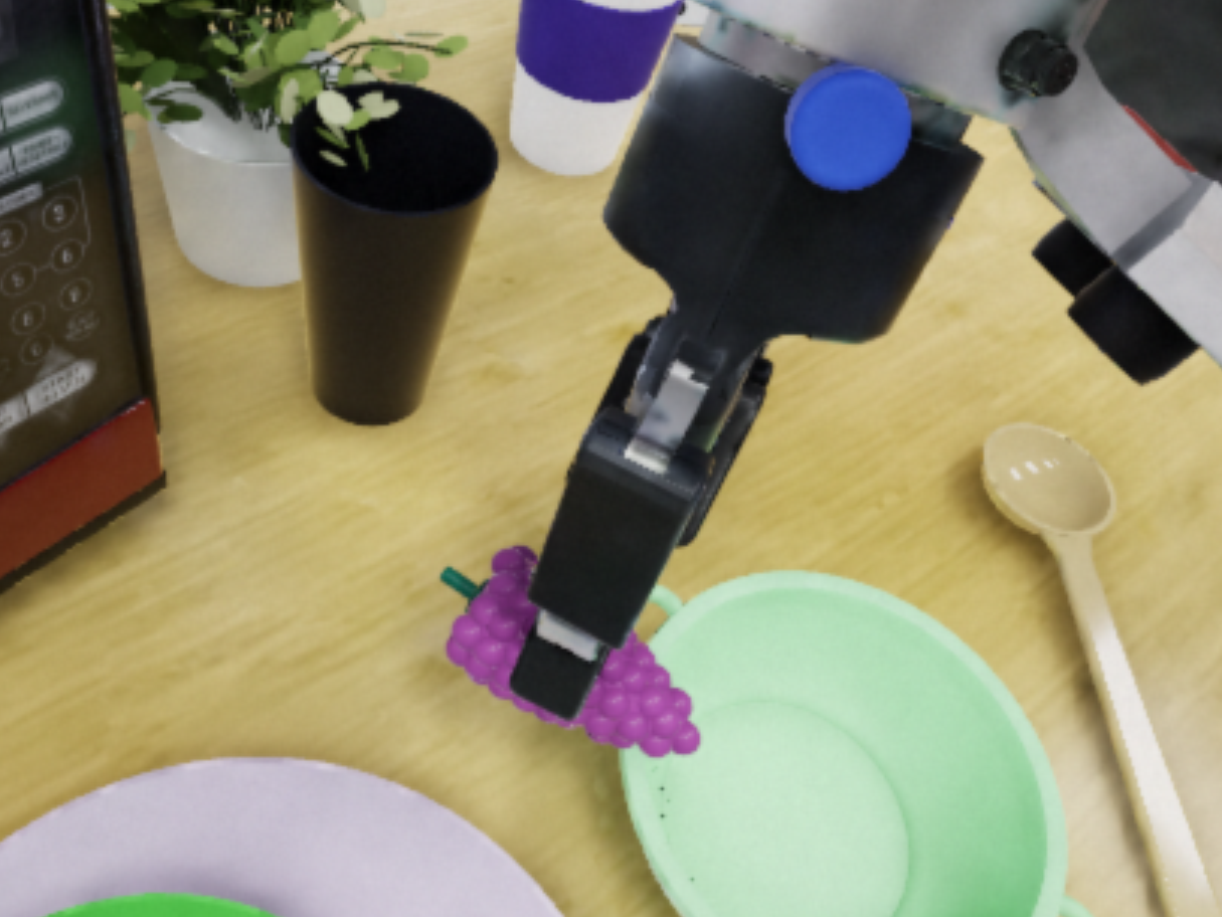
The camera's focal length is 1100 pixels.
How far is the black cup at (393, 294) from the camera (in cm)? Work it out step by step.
Real size ~ 14.3 cm
Edges: (393, 82), (393, 421)
Size in the image = 421 - 82 = 339 px
Depth = focal length * real size / size in the image = 1100 * 14.3 / 339 = 46.4 cm
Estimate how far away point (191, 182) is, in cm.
47.9
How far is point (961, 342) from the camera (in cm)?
60.1
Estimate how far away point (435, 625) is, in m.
0.443
